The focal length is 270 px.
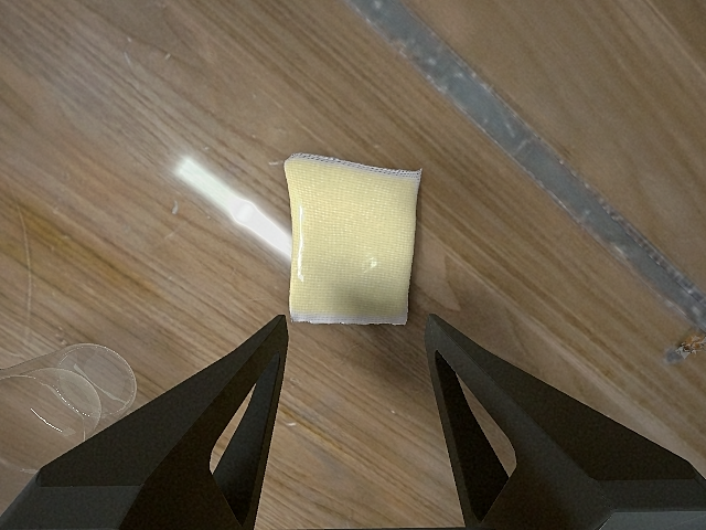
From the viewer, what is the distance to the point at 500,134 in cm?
16.7

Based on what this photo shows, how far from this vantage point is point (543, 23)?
157mm

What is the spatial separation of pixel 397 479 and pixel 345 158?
238 millimetres

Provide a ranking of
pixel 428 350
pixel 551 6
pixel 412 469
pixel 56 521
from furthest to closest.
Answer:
pixel 412 469, pixel 551 6, pixel 428 350, pixel 56 521

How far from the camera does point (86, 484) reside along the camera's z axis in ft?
0.131

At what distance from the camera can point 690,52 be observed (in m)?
0.160

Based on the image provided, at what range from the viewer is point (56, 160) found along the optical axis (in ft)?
0.550

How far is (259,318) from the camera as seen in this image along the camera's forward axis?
0.187 metres

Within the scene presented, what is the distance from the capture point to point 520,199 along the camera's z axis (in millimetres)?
174

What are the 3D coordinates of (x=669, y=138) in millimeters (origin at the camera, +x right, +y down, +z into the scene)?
(194, -77, 168)

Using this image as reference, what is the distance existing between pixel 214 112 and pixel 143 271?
111 mm

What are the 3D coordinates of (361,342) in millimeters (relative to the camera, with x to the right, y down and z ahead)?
(6, 54, 191)

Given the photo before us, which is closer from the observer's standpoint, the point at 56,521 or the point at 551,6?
the point at 56,521

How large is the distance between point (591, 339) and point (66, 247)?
0.357 meters

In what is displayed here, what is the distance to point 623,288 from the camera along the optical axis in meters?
0.186

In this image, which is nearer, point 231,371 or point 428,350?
point 231,371

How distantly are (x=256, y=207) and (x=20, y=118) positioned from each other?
0.146 metres
